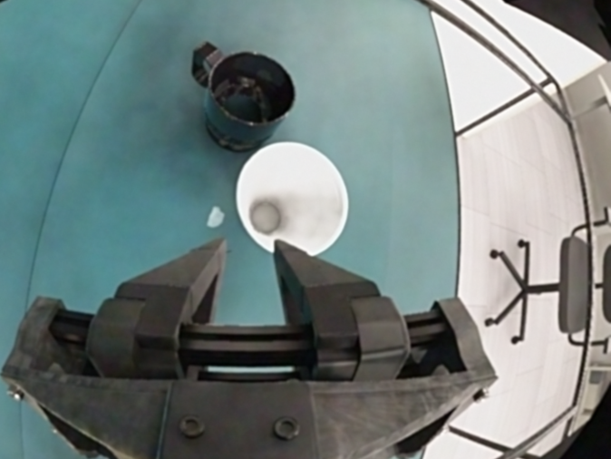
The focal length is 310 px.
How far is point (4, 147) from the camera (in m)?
0.23
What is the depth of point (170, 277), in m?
0.10
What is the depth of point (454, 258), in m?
0.33
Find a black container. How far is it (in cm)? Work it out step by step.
Location: (266, 91)
Edge pixels: (226, 149), (250, 51)
Apparent size = √((250 - 226)² + (149 - 51)²) = 101 px
True size ≈ 9.3 cm
Depth = focal length × true size / apparent size = 310 × 9.3 / 101 = 28.5 cm
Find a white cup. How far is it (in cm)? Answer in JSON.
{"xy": [280, 180], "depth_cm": 25.8}
